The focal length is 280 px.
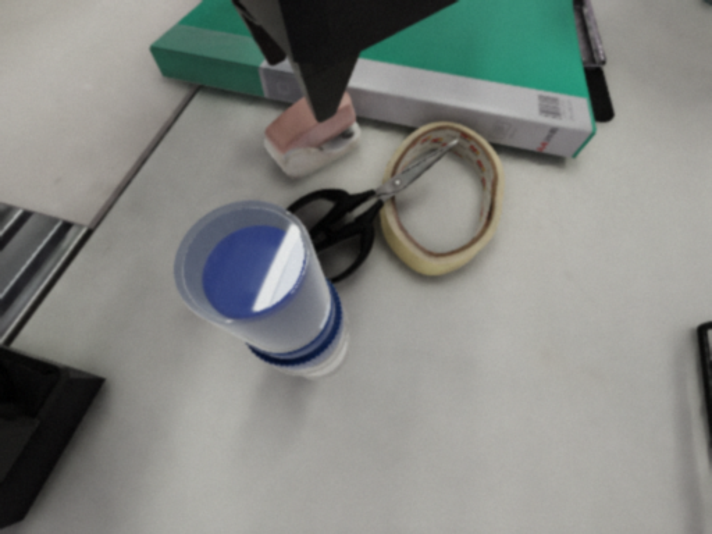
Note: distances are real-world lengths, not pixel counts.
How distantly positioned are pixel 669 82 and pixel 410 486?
0.373 metres

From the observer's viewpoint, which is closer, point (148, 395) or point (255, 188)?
point (148, 395)

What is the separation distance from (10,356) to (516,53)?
0.359 metres

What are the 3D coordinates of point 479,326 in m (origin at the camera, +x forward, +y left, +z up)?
(0.158, -0.069, -0.033)

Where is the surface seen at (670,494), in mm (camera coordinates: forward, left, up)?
(130, -145, -105)

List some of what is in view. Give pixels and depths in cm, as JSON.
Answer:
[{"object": "black scissors", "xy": [391, 188], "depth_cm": 16.4}, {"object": "beige tape roll", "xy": [488, 166], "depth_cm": 18.3}]

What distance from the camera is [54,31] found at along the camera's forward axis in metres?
0.250

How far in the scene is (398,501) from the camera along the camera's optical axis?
0.416 ft

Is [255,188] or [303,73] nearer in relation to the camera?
[303,73]

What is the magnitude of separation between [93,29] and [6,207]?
0.186 m

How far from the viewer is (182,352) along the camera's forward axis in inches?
5.89

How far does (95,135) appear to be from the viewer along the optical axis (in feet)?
0.667

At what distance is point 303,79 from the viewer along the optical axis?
0.366 feet

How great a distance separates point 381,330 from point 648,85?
31.4 cm

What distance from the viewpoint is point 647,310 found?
0.163 m

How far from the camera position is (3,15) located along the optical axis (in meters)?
0.257

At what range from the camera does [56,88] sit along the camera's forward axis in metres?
0.222
